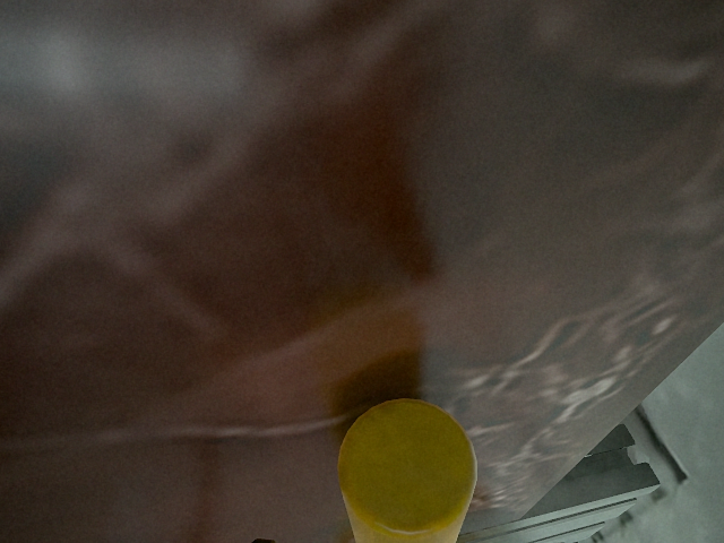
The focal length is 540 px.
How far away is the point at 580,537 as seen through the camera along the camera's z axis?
0.27 metres

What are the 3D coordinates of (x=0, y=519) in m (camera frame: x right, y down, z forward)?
(-0.064, 0.044, 0.099)

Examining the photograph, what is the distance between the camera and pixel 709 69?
2.44 inches

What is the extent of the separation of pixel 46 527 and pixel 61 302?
6.7 centimetres

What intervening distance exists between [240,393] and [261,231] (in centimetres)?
3.6

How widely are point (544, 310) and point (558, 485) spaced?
6.17 inches

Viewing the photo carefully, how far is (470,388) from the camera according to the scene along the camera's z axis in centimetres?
10.9

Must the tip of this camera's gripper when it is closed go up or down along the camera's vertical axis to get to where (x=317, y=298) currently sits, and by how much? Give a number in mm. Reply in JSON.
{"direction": "up", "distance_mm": 50}

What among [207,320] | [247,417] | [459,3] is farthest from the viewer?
[247,417]

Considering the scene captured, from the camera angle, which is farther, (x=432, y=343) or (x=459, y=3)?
(x=432, y=343)

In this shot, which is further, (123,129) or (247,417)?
(247,417)

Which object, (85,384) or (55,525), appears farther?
(55,525)

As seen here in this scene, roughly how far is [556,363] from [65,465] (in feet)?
0.30

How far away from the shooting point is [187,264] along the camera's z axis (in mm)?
64

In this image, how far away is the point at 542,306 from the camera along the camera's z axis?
0.09 metres

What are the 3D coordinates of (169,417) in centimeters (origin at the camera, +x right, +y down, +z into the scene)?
(-3.1, 2.4, 8.8)

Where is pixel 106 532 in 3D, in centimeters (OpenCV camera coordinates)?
(-5.3, 5.4, 11.4)

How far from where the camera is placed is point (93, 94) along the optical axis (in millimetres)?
47

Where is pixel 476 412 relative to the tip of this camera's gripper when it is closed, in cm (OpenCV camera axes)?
(1.7, -2.2, 2.3)

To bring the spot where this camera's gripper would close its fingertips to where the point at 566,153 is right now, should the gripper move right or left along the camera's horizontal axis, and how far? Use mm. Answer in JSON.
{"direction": "right", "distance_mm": 17}

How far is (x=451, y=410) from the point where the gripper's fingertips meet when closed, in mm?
32

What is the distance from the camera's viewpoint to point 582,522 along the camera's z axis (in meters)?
0.24

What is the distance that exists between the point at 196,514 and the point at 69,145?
96 mm

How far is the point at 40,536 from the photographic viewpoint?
108 mm

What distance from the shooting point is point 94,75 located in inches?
1.81

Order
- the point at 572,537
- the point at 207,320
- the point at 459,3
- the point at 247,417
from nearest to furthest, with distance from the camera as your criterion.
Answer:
the point at 459,3 < the point at 207,320 < the point at 247,417 < the point at 572,537

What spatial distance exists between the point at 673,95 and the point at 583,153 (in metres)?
0.01
